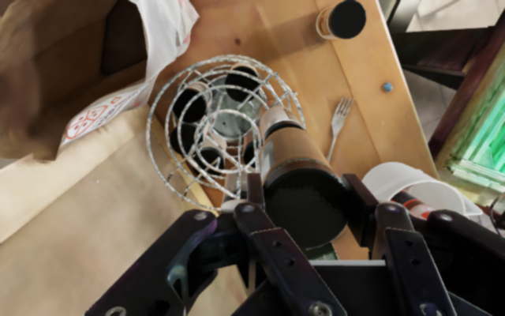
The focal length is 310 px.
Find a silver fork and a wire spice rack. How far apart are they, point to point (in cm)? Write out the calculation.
Silver fork: pixel (335, 126), depth ≈ 52.1 cm
Wire spice rack: pixel (231, 124), depth ≈ 50.7 cm
Difference in the image plane ≈ 17.4 cm
Depth difference = 52.1 - 50.7 = 1.4 cm
Straight-line distance = sqrt(difference in the image plane^2 + depth difference^2) = sqrt(17.4^2 + 1.4^2) = 17.5 cm
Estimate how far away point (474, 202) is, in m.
0.702
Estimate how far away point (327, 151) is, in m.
0.540
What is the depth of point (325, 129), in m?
0.526
